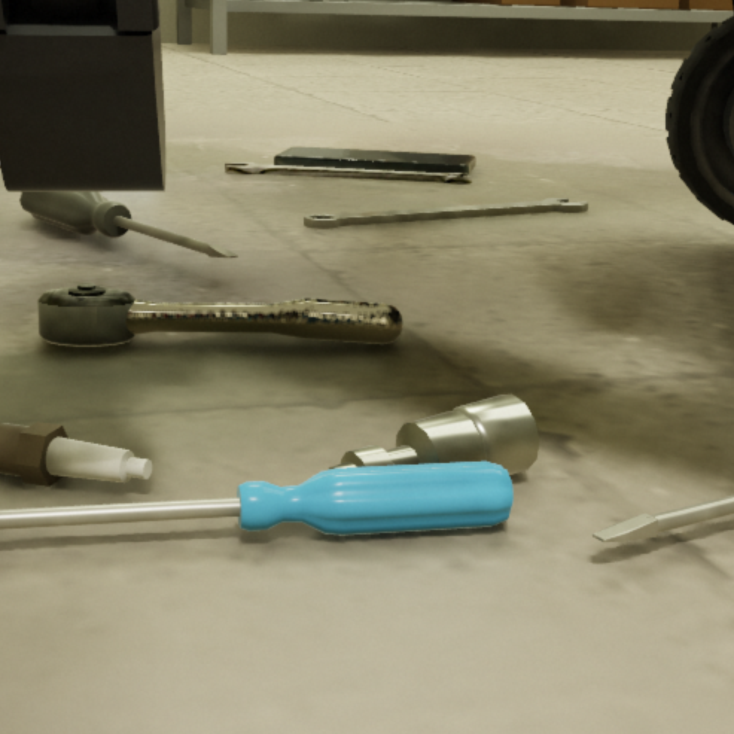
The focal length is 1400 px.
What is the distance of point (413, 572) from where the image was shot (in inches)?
15.03

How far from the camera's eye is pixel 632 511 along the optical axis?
1.411 feet

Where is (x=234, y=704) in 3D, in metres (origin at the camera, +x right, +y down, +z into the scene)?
(-0.029, 0.075, 0.310)

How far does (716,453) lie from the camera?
486 mm

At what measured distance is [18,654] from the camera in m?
0.330

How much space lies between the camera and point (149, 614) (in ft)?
1.158

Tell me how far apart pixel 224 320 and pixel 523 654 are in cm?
30.1

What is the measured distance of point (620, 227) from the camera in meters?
0.942

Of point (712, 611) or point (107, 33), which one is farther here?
point (712, 611)

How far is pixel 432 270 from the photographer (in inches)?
30.85

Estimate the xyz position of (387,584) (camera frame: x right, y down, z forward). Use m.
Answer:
(0.006, 0.058, 0.374)

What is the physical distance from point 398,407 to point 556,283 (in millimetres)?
252

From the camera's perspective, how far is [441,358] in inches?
23.65

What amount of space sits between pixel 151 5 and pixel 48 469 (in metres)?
0.183

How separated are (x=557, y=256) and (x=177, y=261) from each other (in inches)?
8.83

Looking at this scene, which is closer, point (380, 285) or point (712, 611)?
point (712, 611)

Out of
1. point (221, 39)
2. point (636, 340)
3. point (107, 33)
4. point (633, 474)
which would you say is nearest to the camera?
point (107, 33)

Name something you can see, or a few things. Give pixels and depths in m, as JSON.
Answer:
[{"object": "blue screwdriver", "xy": [343, 505], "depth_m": 0.394}, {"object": "spark plug", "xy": [5, 444], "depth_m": 0.436}, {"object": "silver ratchet handle", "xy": [70, 313], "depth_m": 0.594}, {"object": "silver wrench", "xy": [550, 207], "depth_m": 0.989}, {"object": "grey handled screwdriver", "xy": [78, 206], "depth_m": 0.838}]
